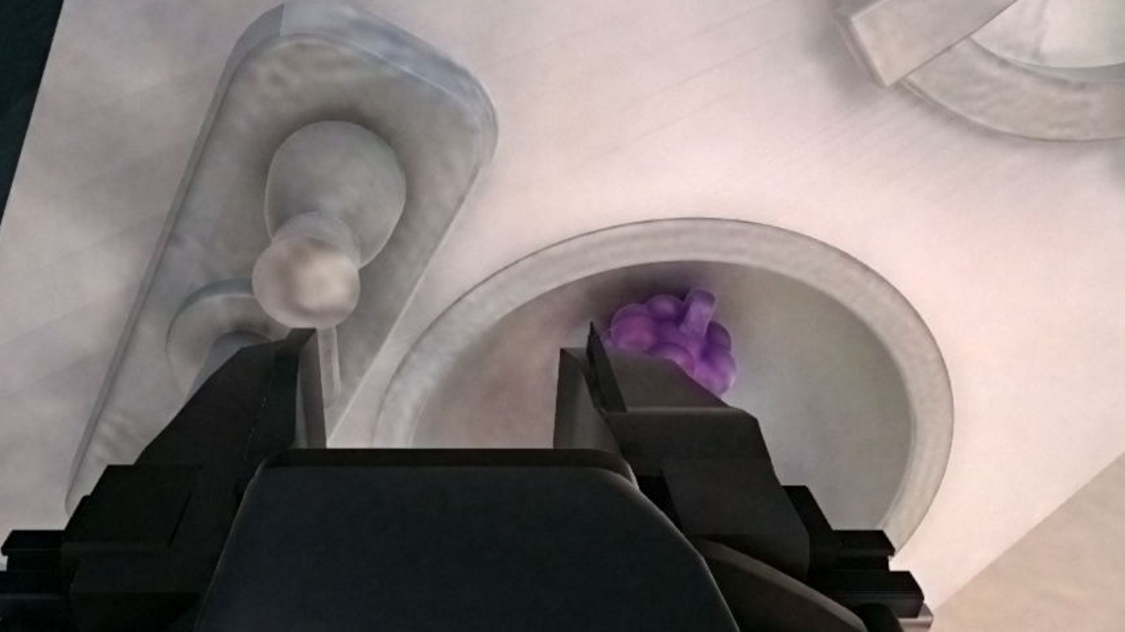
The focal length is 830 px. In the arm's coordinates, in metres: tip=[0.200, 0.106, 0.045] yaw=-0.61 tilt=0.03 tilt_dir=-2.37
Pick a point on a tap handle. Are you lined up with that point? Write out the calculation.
Tap handle: pixel (314, 231)
Where the gripper would land: (446, 223)
Offset right in the image ~ -0.022 m
Offset up in the image ~ 0.019 m
Image right, in the arm's axes = (cos(yaw), sin(yaw)) = (cos(-0.61), sin(-0.61)) = (0.820, -0.573)
Image up, in the arm's axes = (-sin(yaw), cos(yaw)) = (0.573, 0.820)
Move = offset right * image right + offset up * image up = -0.022 * (0.820, -0.573) + 0.019 * (0.573, 0.820) = (-0.007, 0.028) m
New position = tip + move = (0.200, 0.106) + (-0.007, 0.028) = (0.193, 0.134) m
Length of the move = sqrt((-0.007)**2 + 0.028**2) = 0.029 m
Lined up (within 0.02 m)? 0.029 >= 0.02, so no
